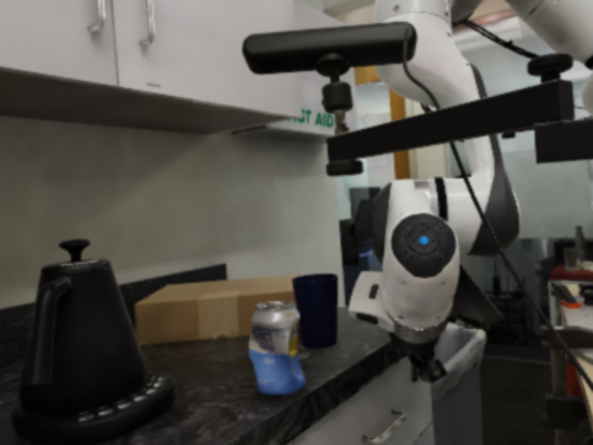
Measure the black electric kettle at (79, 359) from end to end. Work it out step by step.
Physical size ≈ 15.9 cm
Opposite edges: (71, 274), (85, 409)
Size in the image = √((85 − 71)² + (409 − 274)²) = 136 px
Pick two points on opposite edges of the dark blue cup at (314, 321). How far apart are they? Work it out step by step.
Physical size ≈ 13.6 cm
Opposite edges: (314, 274), (314, 349)
Size in the image = 349 − 274 = 75 px
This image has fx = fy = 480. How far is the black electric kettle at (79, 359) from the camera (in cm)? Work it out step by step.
Depth = focal length × physical size ÷ size in the image = 480 × 15.9 ÷ 136 = 56.1 cm
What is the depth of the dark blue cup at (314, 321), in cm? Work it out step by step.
Depth = focal length × physical size ÷ size in the image = 480 × 13.6 ÷ 75 = 87.0 cm
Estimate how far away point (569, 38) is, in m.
0.70
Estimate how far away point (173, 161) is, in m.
1.21
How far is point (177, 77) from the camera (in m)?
0.84
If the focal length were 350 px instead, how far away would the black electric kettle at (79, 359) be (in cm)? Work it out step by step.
Depth = focal length × physical size ÷ size in the image = 350 × 15.9 ÷ 136 = 40.9 cm
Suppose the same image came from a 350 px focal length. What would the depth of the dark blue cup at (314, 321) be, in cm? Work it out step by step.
Depth = focal length × physical size ÷ size in the image = 350 × 13.6 ÷ 75 = 63.5 cm
